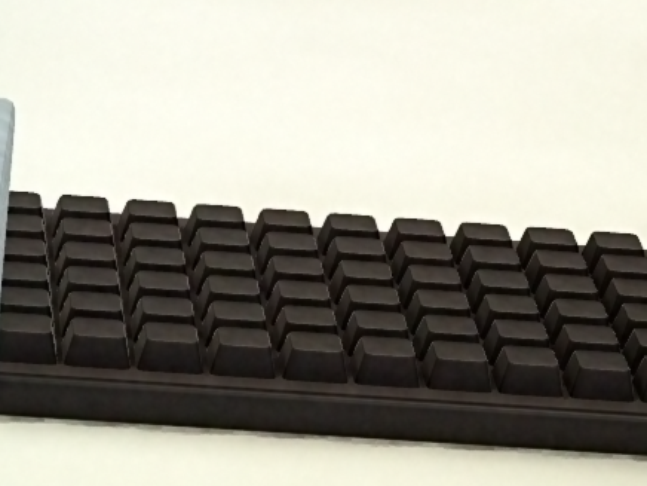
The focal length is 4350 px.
Q1. At what distance from the camera does the computer keyboard seen at (631, 376) appear? I need it in feet.
A1. The camera is 4 feet from the computer keyboard seen at (631, 376).

Q2. Work out how far the surface at (631, 100) is from the camera's viewpoint. I need it in feet.
A2. 5 feet, roughly.

Q3. From this vantage point, how far off is the surface at (211, 48)? I need it in feet.
A3. The camera is 5 feet from the surface at (211, 48).

Q4. Any idea how far the surface at (171, 464) is from the surface at (24, 107)? I need it in feet.
A4. Around 1 foot.

Q5. From where this photo was taken, how far away is the surface at (171, 464)? I need it in feet.
A5. Looks like 4 feet.

Q6. Say the depth of the surface at (24, 107). I need it in feet.
A6. Approximately 4 feet.

Q7. Let me know the depth of the surface at (527, 165). I need it in feet.
A7. The surface at (527, 165) sits about 4 feet away.

Q8. Depth estimate for the surface at (273, 67), please. I need it in feet.
A8. Close to 5 feet.

